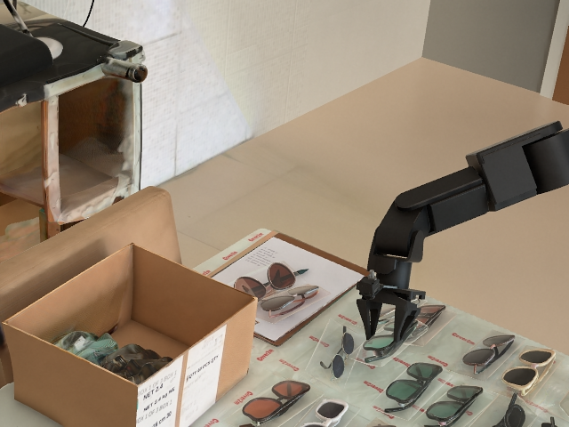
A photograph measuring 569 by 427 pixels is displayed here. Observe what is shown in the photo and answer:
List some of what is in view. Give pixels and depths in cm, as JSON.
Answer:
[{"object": "brown aviator sunglasses", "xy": [263, 279], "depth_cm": 201.4}]

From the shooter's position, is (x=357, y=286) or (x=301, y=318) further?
(x=301, y=318)

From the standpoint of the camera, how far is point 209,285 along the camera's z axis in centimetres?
179.2

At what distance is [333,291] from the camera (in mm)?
2066

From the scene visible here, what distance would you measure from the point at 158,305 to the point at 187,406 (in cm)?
26.1

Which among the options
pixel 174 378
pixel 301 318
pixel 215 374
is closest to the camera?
pixel 174 378

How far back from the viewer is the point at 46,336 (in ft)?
5.63

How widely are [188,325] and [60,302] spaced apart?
23.8cm

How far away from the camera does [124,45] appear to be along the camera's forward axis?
282.9cm

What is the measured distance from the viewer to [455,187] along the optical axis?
5.974 ft

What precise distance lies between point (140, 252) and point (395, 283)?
0.43 m

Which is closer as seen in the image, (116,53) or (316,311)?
(316,311)

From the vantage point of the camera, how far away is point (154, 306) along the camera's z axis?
1884mm

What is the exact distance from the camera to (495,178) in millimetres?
1822

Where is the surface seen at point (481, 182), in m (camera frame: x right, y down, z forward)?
(0.330, -0.051, 1.827)

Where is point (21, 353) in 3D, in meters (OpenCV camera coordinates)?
(-0.396, 0.211, 1.640)

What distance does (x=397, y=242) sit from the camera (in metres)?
1.79

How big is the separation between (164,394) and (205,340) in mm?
107
